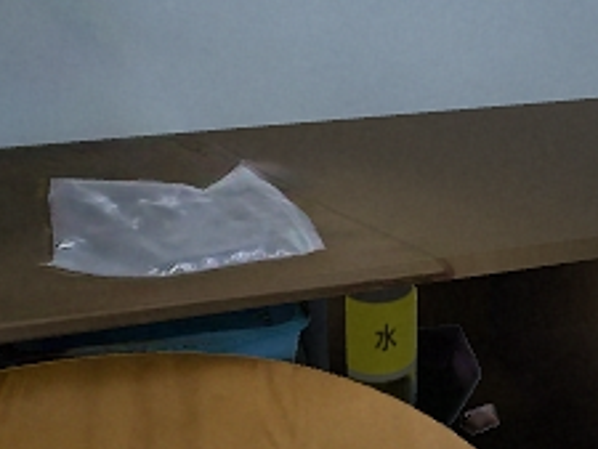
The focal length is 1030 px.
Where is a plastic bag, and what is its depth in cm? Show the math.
Location: (237, 216)
Endpoints: (53, 232), (305, 214)
Size in the image = √((305 − 53)² + (232 − 214)²) = 253 px
Physical size ≈ 21.5 cm
Distance from the camera = focal length × physical size ÷ size in the image = 1030 × 21.5 ÷ 253 = 87.5 cm
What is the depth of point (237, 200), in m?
0.932
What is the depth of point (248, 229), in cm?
87.5
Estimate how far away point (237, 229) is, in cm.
87.6
